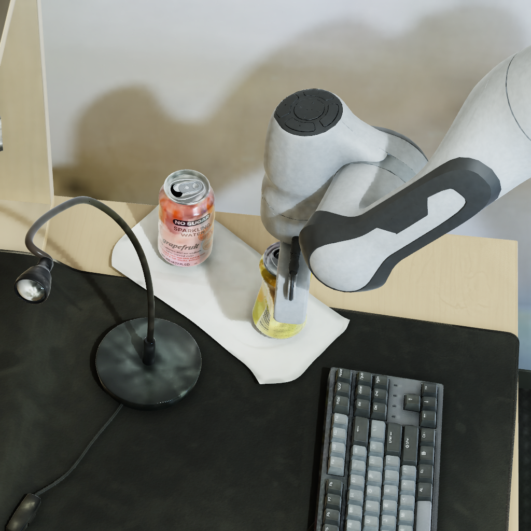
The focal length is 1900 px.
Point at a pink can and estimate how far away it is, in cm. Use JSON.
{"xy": [185, 224], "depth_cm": 222.5}
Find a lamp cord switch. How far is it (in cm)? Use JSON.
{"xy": [16, 523], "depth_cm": 204.9}
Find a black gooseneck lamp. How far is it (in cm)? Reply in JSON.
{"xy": [135, 368], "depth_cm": 218.2}
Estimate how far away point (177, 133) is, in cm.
274.2
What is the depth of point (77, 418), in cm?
216.1
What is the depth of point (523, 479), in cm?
305.6
